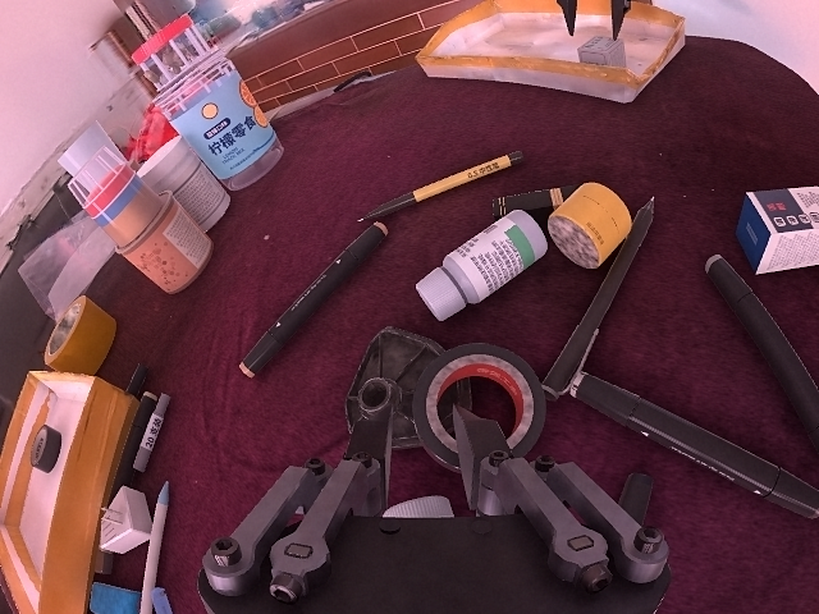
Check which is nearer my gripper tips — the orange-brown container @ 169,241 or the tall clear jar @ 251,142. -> closer: the orange-brown container
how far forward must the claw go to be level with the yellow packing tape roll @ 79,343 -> Roughly 7.4 inches.
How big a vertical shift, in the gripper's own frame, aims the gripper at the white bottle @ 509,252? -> You need 2.7 inches up.
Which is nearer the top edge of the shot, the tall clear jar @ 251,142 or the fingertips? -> The tall clear jar @ 251,142 is closer to the top edge than the fingertips.
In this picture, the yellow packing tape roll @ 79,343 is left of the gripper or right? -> The answer is left.
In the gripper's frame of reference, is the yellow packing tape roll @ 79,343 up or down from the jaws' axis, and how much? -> Go 1.0 inches down.
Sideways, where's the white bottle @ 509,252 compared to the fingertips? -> Should be 2.0 inches right.
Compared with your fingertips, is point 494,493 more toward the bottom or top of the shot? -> Point 494,493 is closer to the bottom edge than the fingertips.
